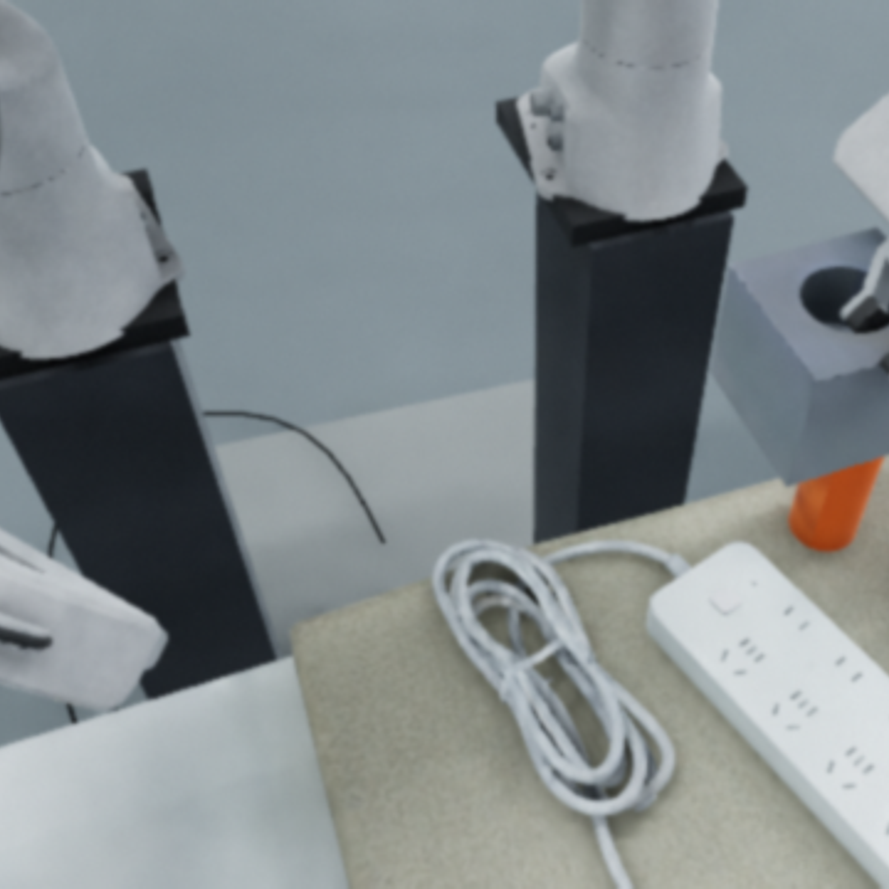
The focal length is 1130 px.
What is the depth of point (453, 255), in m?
2.138
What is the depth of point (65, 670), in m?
0.380
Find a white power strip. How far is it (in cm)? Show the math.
Position in the image: (830, 712)
Edge pixels: (764, 760), (867, 657)
Span in pixels = √((867 - 764)² + (760 - 657)²) = 146 px
Actual span ≈ 8.6 cm
Distance from the camera = focal length × actual span / span in pixels = 1130 × 8.6 / 146 = 66.6 cm
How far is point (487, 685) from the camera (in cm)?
66.7
